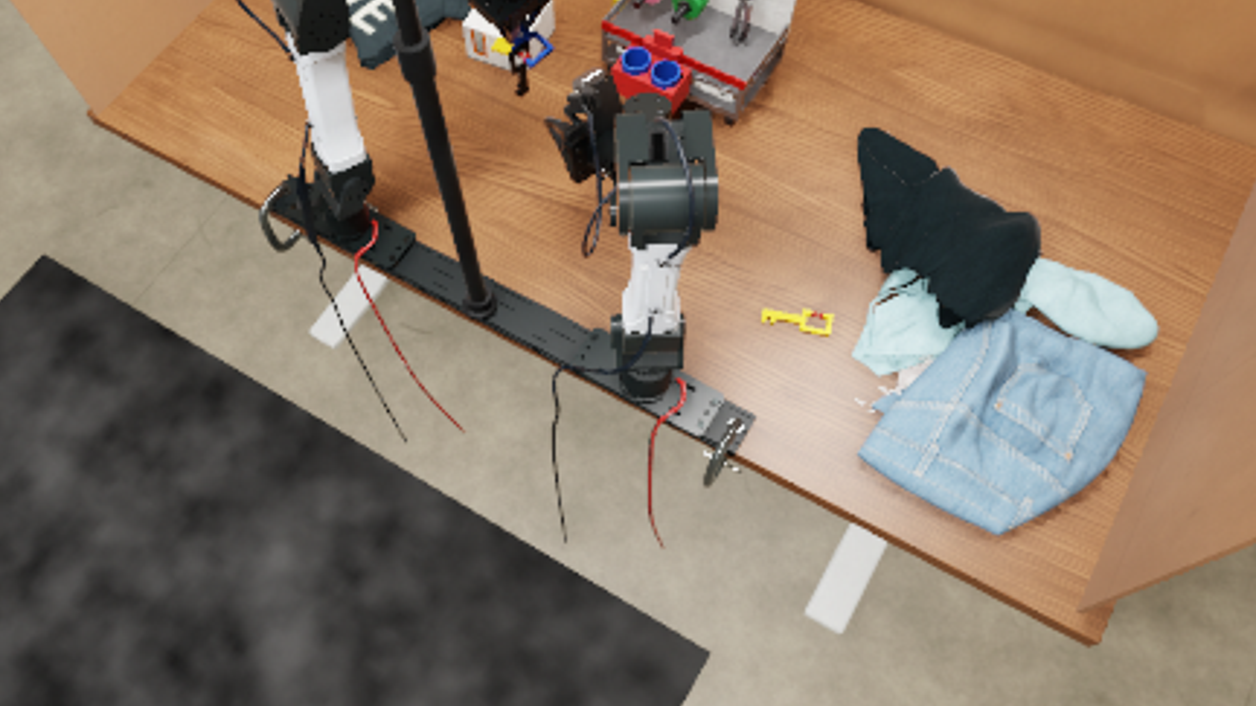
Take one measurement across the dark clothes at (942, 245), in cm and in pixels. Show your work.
Physical size ≈ 24.1 cm
Opposite edges: (863, 200), (1021, 290)
Apparent size = √((1021 − 863)² + (290 − 200)²) = 182 px
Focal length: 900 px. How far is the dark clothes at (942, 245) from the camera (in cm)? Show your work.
Depth = focal length × physical size ÷ apparent size = 900 × 24.1 ÷ 182 = 119.2 cm
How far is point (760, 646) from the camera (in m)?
1.771
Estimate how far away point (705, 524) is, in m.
1.878
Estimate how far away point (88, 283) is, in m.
2.255
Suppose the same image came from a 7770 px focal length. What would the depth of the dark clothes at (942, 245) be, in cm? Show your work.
Depth = focal length × physical size ÷ apparent size = 7770 × 24.1 ÷ 182 = 1028.9 cm
